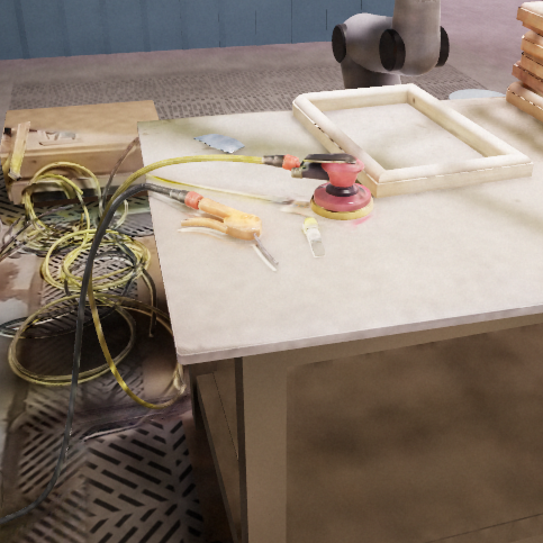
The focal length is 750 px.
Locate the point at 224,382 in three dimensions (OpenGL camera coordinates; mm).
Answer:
(-110, -260, -1778)

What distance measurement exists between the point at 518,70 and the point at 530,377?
735mm

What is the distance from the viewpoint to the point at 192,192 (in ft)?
4.078

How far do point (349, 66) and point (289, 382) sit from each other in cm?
93.7

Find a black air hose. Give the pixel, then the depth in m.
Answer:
(77, 360), 1.597 m

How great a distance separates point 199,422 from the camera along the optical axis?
1.884 m

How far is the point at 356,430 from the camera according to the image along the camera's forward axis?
163.5cm

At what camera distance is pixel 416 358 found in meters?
1.845

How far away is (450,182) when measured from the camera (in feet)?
4.296

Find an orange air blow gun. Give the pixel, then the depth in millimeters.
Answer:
(240, 227), 1150 millimeters

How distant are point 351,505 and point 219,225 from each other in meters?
0.643

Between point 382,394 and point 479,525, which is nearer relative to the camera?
point 479,525

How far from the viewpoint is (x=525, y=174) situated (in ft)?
4.437

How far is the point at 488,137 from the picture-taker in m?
1.425

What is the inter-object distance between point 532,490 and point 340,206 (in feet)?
2.394

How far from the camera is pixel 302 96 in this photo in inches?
64.25

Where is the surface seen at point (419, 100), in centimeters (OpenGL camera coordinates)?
(33.3, 38.4, -165.3)

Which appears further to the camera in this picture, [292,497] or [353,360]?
[353,360]

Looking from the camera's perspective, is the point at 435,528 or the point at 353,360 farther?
the point at 353,360
